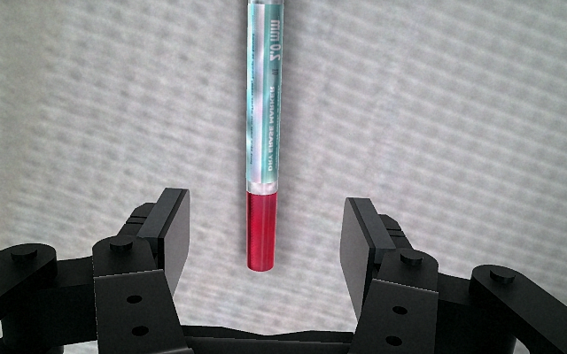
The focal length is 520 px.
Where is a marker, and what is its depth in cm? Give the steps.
Position in the image: (259, 159)
Edges: (247, 96), (280, 97)
Size in pixels = sqrt((280 - 247)^2 + (97 - 96)^2) = 33 px
True size ≈ 1.6 cm
Distance = focal length * true size / size in pixels = 520 * 1.6 / 33 = 25.2 cm
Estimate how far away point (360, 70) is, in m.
0.254
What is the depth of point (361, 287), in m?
0.131
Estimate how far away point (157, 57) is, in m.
0.249
